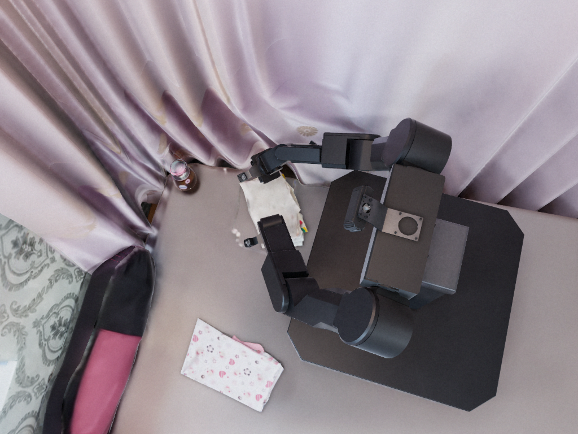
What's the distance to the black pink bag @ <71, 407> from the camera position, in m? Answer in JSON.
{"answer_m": 1.53}

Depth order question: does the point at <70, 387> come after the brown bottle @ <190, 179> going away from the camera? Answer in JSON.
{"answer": false}

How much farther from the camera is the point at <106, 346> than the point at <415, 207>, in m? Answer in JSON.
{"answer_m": 0.52}

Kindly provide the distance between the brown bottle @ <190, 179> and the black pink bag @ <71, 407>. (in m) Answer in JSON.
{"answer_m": 0.81}

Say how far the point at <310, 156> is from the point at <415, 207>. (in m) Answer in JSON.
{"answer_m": 0.55}

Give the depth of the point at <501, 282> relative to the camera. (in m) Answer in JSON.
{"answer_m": 1.52}

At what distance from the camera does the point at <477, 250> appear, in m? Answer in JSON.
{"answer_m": 1.55}

